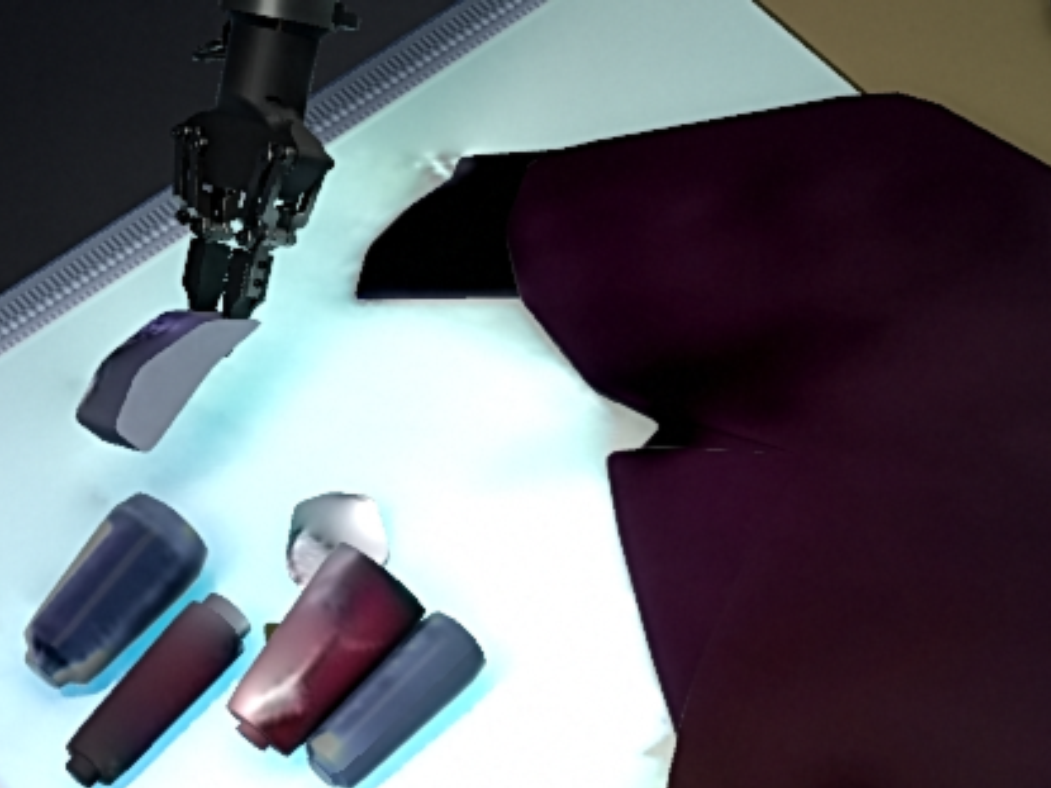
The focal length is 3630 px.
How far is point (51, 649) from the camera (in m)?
1.932
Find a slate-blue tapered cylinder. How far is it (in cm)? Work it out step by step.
Position in the image: (421, 690)
Edge pixels: (319, 778), (467, 631)
Size in pixels = sqrt((467 - 319)^2 + (778 - 631)^2) = 209 px
Physical size: about 11.1 cm
Distance = focal length * physical size / size in pixels = 3630 * 11.1 / 209 = 192.8 cm
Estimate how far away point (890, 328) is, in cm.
202.1
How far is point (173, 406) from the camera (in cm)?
194.8
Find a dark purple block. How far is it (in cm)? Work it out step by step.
Position in the image: (122, 406)
Edge pixels: (99, 437), (208, 311)
Size in pixels = sqrt((208 - 99)^2 + (437 - 311)^2) = 167 px
Physical size: about 9.5 cm
Distance = focal length * physical size / size in pixels = 3630 * 9.5 / 167 = 206.5 cm
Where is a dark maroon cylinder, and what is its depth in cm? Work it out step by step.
Position in the image: (135, 718)
Edge pixels: (69, 775), (237, 607)
Size in pixels = sqrt((237 - 69)^2 + (775 - 607)^2) = 238 px
Physical size: about 12.8 cm
Distance = focal length * physical size / size in pixels = 3630 * 12.8 / 238 = 195.2 cm
